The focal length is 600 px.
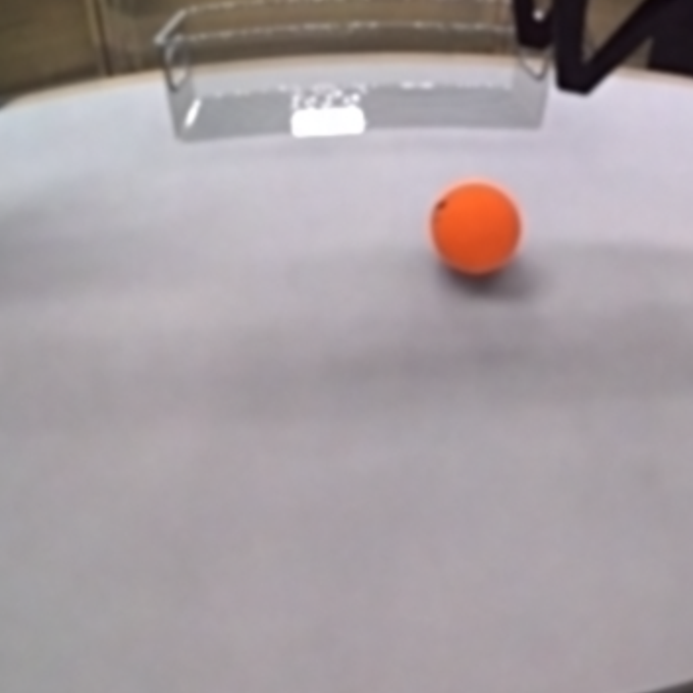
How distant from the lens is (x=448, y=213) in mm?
241

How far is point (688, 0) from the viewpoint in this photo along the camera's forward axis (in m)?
0.160

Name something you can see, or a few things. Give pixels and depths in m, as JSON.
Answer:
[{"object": "orange ping pong ball", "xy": [487, 234], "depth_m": 0.236}, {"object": "clear plastic bin", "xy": [330, 61], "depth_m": 0.339}]

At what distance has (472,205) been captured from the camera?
236mm

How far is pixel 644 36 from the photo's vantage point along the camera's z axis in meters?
0.179

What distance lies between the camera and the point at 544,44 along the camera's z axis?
0.236 metres
